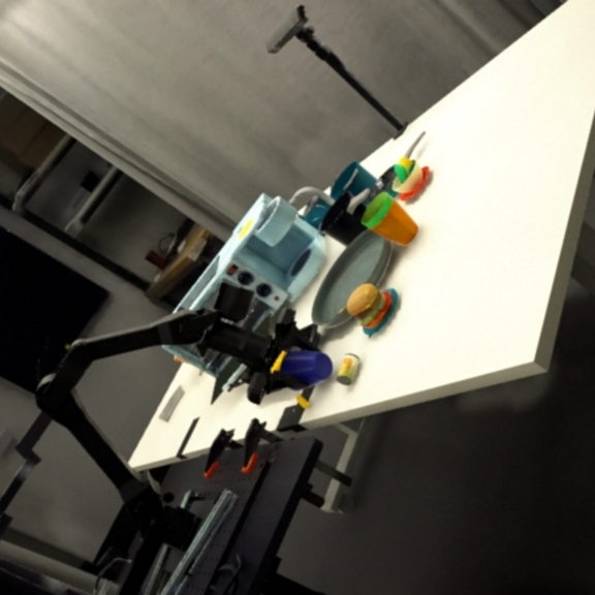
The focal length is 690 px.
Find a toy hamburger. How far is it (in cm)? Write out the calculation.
Pixel: (367, 311)
Edges: (350, 296), (386, 315)
Size in pixels = √((386 − 350)² + (315 − 296)²) = 41 px
Physical size ≈ 7.4 cm
Depth = focal length × physical size ÷ size in pixels = 690 × 7.4 ÷ 41 = 124.5 cm
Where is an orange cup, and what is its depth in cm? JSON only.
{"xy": [399, 233], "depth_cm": 135.4}
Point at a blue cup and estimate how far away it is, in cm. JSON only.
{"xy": [321, 367], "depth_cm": 128.5}
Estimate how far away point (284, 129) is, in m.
2.800
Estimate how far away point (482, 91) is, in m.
1.533
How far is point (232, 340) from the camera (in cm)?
128.0
